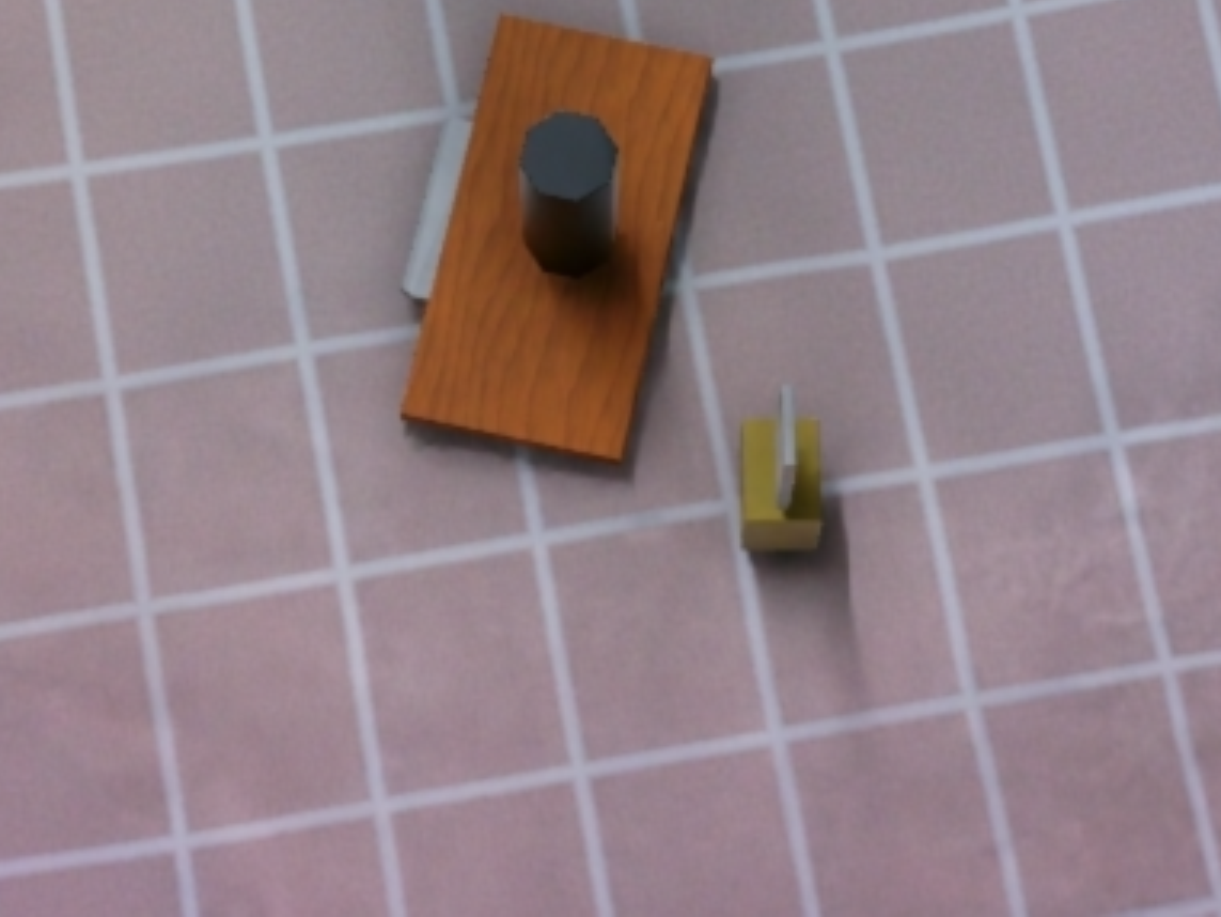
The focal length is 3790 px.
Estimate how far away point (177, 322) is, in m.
0.77
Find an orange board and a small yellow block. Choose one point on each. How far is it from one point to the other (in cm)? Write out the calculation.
Orange board: pixel (575, 155), depth: about 73.0 cm
Small yellow block: pixel (796, 463), depth: about 71.1 cm
Difference across the image: about 7.2 cm
Depth difference = 73.0 - 71.1 = 1.9 cm
Distance = sqrt(difference across the image^2 + depth difference^2) = sqrt(7.2^2 + 1.9^2) = 7.4 cm
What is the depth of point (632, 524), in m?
0.76
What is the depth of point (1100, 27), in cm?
79.6
